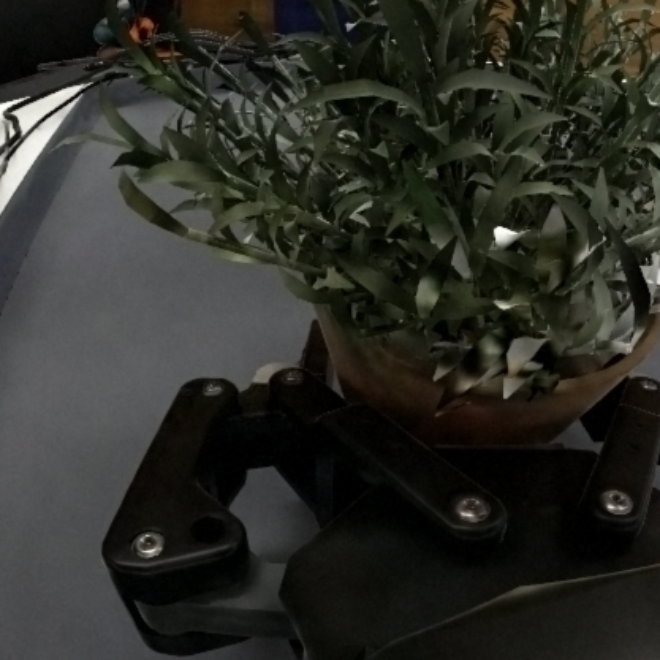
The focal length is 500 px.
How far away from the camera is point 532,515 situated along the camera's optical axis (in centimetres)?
7.8

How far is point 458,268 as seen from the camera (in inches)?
2.57

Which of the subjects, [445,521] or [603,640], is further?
[445,521]

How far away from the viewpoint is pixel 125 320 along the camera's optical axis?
201mm

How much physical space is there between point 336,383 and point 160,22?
1538mm

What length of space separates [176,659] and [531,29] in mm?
185

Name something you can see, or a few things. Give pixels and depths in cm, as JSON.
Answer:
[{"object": "green plant", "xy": [481, 247], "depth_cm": 6.7}]

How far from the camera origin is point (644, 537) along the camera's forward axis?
0.228ft

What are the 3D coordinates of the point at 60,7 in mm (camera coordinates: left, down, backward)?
(704, -807, -968)

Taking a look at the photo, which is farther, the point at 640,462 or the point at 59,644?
the point at 59,644

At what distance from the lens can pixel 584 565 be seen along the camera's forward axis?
0.066 meters

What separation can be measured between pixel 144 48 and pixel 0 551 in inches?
6.13

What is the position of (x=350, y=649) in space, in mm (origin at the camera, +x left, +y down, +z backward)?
(-2, 41, -56)

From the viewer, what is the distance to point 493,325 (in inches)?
2.99

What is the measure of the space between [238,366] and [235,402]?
0.076m

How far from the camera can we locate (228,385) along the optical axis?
0.375 feet

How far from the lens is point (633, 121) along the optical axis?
0.216ft
